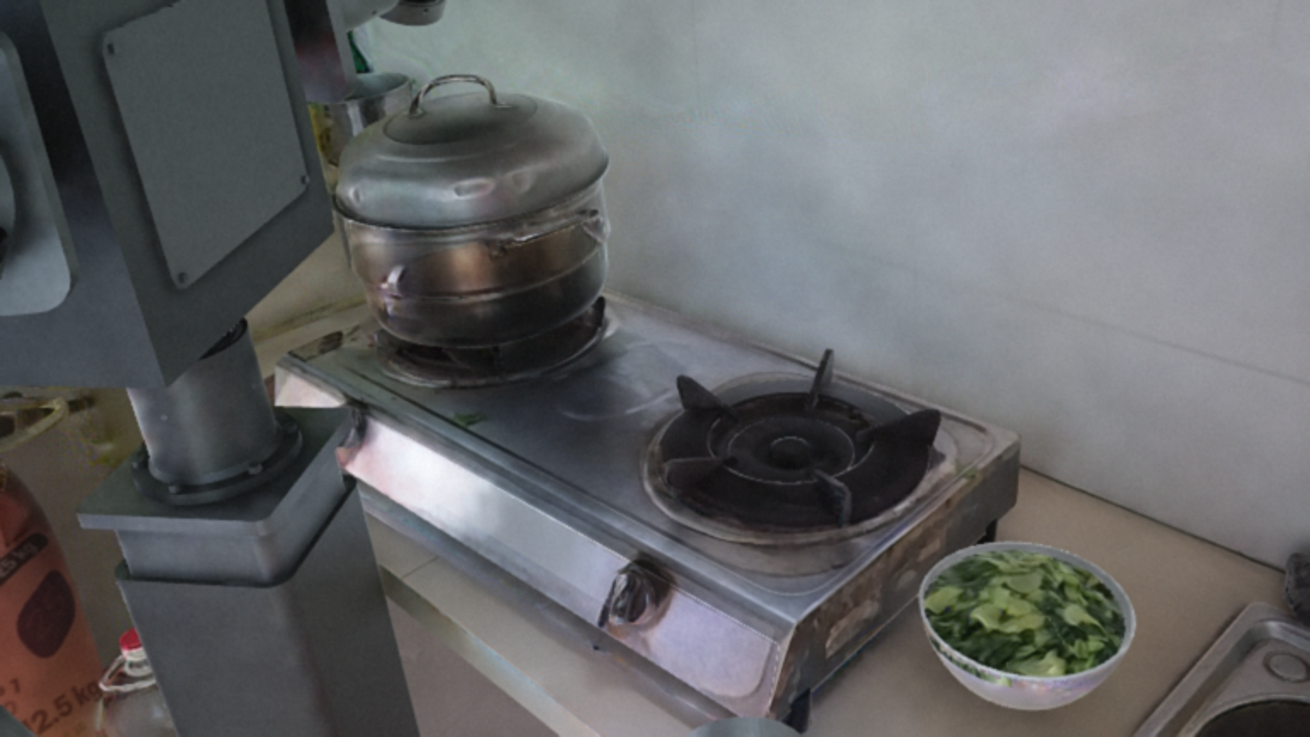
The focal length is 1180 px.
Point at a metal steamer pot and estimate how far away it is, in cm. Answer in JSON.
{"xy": [422, 186], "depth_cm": 109.9}
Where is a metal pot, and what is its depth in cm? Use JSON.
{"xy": [457, 263], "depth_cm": 112.7}
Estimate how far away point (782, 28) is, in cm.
119.1
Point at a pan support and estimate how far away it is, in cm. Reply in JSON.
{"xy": [688, 466], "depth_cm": 98.7}
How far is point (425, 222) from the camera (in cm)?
110.5
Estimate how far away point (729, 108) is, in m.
1.290
